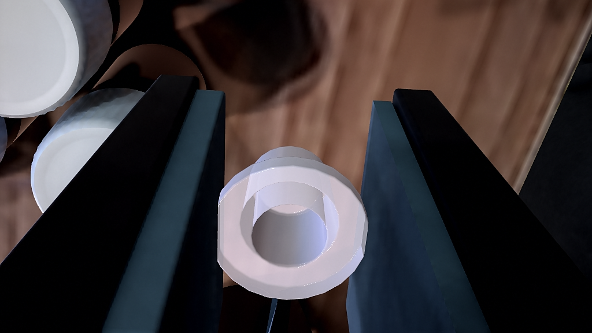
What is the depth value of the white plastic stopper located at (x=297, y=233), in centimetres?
7.1 cm.
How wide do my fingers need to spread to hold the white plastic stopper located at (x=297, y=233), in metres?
0.016 m.
